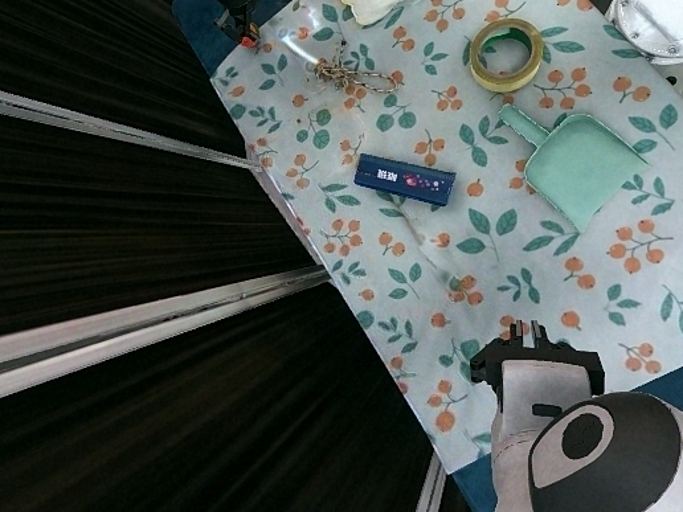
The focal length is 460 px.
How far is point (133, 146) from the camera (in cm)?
111.0
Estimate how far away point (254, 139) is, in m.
0.929
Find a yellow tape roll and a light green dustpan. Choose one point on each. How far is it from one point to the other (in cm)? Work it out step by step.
Yellow tape roll: at (499, 82), depth: about 71.4 cm
Light green dustpan: at (584, 152), depth: about 70.5 cm
Gap across the image: about 16.6 cm
Depth gap = 71.4 - 70.5 = 0.9 cm
Straight-line distance = sqrt(gap across the image^2 + depth gap^2) = sqrt(16.6^2 + 0.9^2) = 16.6 cm
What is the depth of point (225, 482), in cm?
59.8
